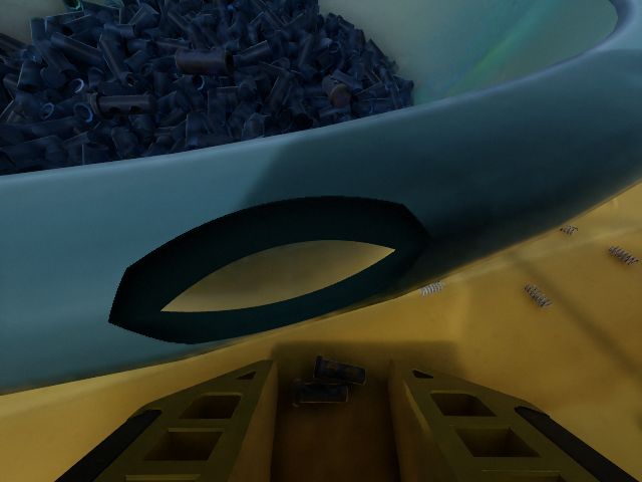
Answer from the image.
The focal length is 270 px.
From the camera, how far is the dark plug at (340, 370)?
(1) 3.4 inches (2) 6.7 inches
(1) 3.4 inches
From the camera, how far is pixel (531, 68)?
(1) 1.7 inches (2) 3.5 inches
(2) 3.5 inches
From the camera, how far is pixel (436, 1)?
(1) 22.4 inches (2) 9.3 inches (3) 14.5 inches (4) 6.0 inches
(4) 6.0 inches
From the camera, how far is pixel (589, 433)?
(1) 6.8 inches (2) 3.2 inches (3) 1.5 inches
(2) 3.2 inches
